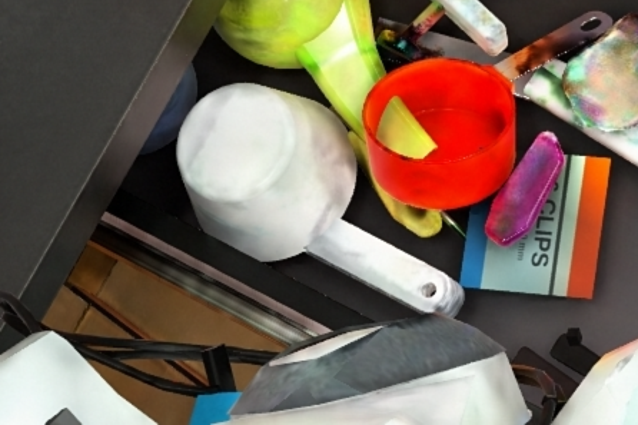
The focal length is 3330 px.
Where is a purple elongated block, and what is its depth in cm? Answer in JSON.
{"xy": [508, 211], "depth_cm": 161.8}
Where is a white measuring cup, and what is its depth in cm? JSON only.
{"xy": [258, 192], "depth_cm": 160.3}
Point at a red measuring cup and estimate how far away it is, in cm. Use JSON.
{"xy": [447, 88], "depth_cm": 165.7}
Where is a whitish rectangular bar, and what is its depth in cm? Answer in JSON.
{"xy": [467, 12], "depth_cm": 163.0}
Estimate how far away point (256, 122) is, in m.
1.61
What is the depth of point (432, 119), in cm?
166.1
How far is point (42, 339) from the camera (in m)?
1.26
